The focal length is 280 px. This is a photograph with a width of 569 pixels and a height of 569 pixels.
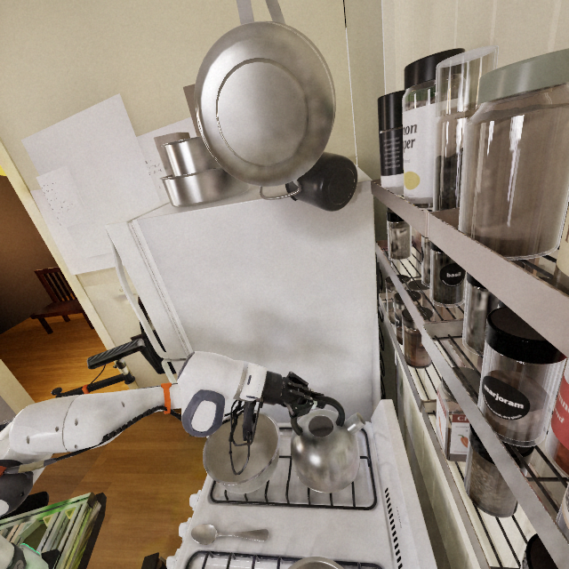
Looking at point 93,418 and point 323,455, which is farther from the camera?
point 323,455

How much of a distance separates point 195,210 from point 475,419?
2.318ft

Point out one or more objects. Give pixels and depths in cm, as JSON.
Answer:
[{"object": "silver kettle", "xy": [324, 435], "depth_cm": 85.7}, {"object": "white panel", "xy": [159, 315], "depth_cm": 91.2}, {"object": "burner grate", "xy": [340, 508], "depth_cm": 70.8}, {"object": "hanging pot", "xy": [259, 74], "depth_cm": 41.4}]

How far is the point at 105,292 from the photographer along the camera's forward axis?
6.254ft

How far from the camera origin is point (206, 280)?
82.8 cm

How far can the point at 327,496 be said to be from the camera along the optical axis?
0.76 meters

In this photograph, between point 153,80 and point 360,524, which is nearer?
point 360,524

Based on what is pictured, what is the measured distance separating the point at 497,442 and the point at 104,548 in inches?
87.81

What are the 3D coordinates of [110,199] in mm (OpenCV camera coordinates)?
(-996, -487, 1598)

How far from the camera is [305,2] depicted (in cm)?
113.4

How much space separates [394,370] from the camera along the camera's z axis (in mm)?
1070

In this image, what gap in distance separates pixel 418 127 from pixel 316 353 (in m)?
0.73

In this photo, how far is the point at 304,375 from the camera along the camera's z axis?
96.8cm

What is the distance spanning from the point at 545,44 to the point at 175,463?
2.41 metres

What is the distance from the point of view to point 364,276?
76.6 centimetres

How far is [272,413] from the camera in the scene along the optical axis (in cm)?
108.4

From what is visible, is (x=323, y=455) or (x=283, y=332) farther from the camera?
(x=283, y=332)

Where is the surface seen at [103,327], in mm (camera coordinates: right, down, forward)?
(-1322, 315, 2038)
